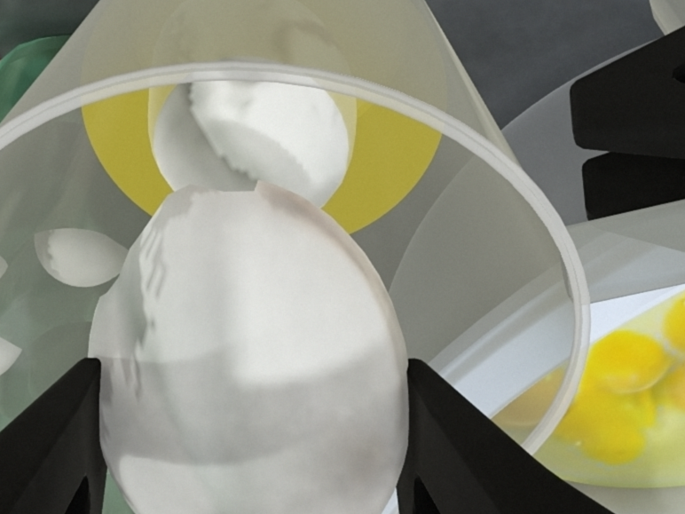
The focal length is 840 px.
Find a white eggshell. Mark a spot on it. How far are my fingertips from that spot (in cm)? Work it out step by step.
Where the fingertips would meet: pixel (252, 395), depth ~ 11.2 cm
White eggshell: pixel (263, 297), depth ~ 9.2 cm
Ahead = object depth - fingertip depth = 9.2 - 11.2 = -2.0 cm
Right of the fingertips ~ 0.2 cm
Down from the fingertips ~ -1.7 cm
Distance = sqrt(ahead**2 + right**2 + down**2) = sqrt((-2.0)**2 + 0.2**2 + (-1.7)**2) = 2.6 cm
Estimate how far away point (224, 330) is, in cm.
8.9
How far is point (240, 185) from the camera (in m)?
0.17
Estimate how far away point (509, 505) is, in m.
0.07
